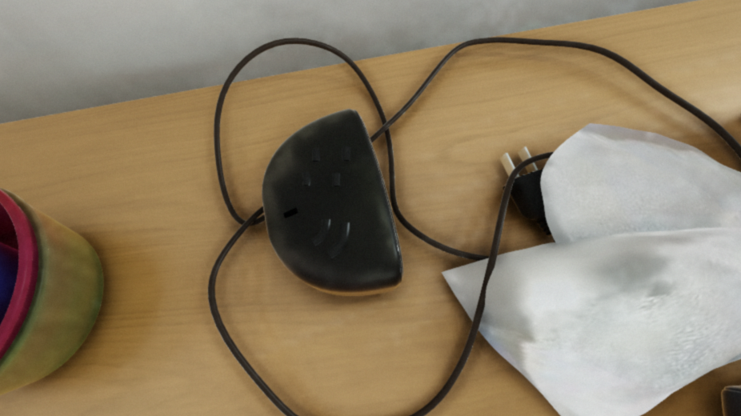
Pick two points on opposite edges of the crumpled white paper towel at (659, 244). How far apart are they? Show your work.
Real size ≈ 14.9 cm
Endpoints: (524, 375), (737, 171)
Size in pixels = √((737 − 524)² + (375 − 171)²) = 295 px
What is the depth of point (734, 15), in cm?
21.5
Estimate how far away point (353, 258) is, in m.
0.145
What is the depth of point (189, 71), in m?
0.273
